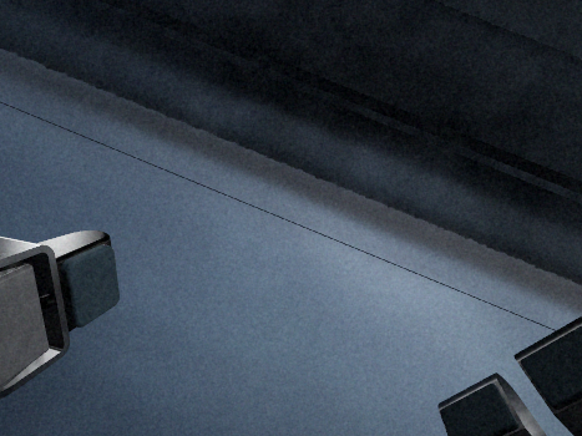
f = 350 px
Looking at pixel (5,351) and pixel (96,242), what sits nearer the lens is pixel (5,351).
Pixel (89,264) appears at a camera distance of 9.8 centimeters.
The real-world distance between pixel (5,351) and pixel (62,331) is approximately 1.7 centimeters.
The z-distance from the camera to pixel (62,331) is 9.5 centimeters.
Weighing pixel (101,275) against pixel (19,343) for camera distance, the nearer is pixel (19,343).
